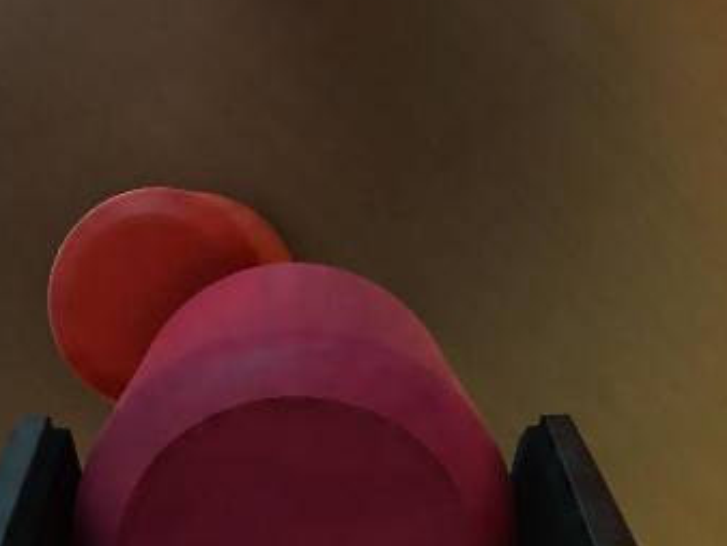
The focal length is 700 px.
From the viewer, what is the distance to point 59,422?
0.238 meters

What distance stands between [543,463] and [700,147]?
23.9 cm

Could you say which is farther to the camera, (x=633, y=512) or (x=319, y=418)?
(x=633, y=512)

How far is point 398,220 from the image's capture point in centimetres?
25.6

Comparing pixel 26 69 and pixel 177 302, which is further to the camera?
pixel 26 69

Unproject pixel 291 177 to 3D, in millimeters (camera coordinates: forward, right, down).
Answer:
(252, -26, -35)

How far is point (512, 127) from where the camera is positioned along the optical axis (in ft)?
0.861

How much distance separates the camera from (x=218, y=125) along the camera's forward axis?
9.80 inches

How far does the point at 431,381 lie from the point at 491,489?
0.015m

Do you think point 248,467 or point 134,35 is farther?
point 134,35

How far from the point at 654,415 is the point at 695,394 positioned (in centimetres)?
2.2

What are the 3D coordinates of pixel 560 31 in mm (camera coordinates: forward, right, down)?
(266, 81, -98)

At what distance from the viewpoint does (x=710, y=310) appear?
10.67 inches

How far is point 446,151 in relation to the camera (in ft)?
0.849

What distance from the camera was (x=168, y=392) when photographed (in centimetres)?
7.6

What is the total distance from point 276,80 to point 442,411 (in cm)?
19.9

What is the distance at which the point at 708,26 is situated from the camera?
0.905 ft
